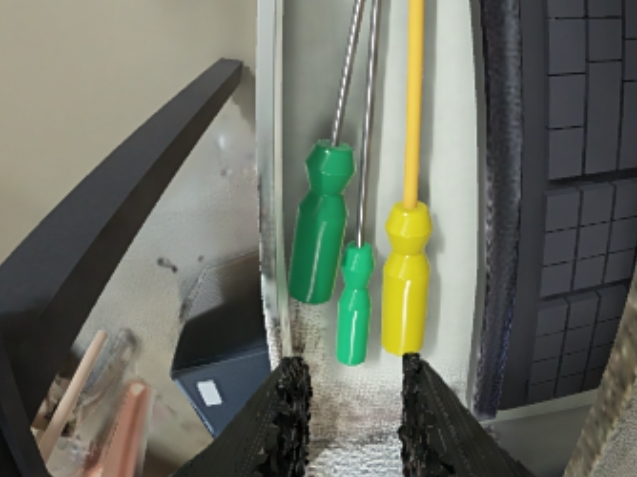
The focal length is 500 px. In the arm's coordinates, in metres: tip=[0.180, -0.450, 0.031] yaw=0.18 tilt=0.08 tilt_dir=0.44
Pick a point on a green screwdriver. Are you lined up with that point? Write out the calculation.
Green screwdriver: at (357, 271)
Spot straight below the gripper: (332, 167)
Gap right in the picture ≈ 0.011 m
Gap up in the picture ≈ -0.054 m
Picture right, in the arm's axes = (cos(yaw), sin(yaw)) = (cos(0.18), sin(0.18)) = (0.984, 0.179)
Picture up, in the arm's axes = (-sin(yaw), cos(yaw)) = (-0.179, 0.984)
Move = gap right × picture right + gap up × picture up = 0.011 × (0.984, 0.179) + (-0.054) × (-0.179, 0.984) = (0.020, -0.051) m
New position = tip + move = (0.180, -0.450) + (0.020, -0.051) = (0.200, -0.501) m
Distance to move = √(0.020² + (-0.051)²) = 0.055 m
Lined up (within 0.02 m)? 0.055 ≥ 0.02, so no
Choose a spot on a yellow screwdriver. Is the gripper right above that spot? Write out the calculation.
Yellow screwdriver: at (414, 287)
Spot straight below the gripper: (332, 167)
Gap right in the picture ≈ 0.038 m
Gap up in the picture ≈ -0.060 m
Picture right, in the arm's axes = (cos(yaw), sin(yaw)) = (cos(0.18), sin(0.18)) = (0.984, 0.179)
Picture up, in the arm's axes = (-sin(yaw), cos(yaw)) = (-0.179, 0.984)
Move = gap right × picture right + gap up × picture up = 0.038 × (0.984, 0.179) + (-0.060) × (-0.179, 0.984) = (0.048, -0.052) m
New position = tip + move = (0.180, -0.450) + (0.048, -0.052) = (0.228, -0.502) m
Distance to move = √(0.048² + (-0.052)²) = 0.071 m
Lined up (within 0.02 m)? 0.071 ≥ 0.02, so no
